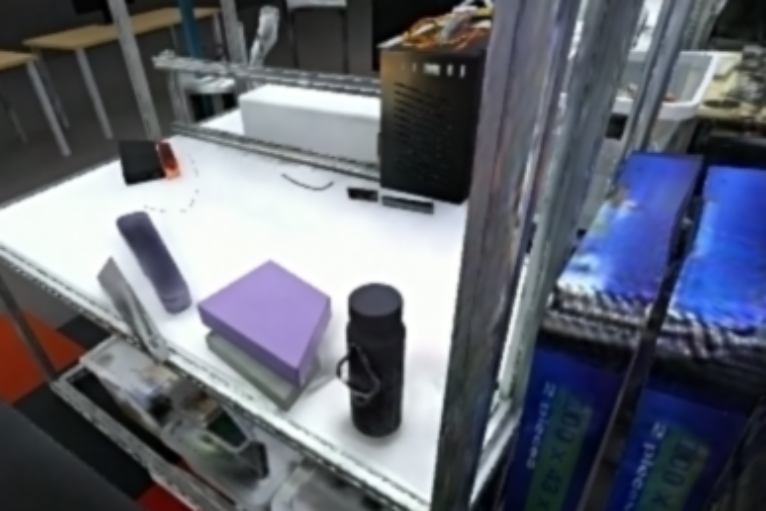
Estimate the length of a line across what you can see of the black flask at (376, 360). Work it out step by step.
True size ≈ 8.3 cm
Endpoints: (340, 359), (403, 361)
Size in pixels = √((403 - 340)² + (361 - 359)²) = 63 px
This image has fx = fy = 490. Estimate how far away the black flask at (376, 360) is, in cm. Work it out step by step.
Depth = focal length × true size / size in pixels = 490 × 8.3 / 63 = 64.6 cm
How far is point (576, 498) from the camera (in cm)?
62.8
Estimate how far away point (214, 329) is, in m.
0.888
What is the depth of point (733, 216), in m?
0.608
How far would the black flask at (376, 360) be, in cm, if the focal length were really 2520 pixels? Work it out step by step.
Depth = focal length × true size / size in pixels = 2520 × 8.3 / 63 = 332.0 cm
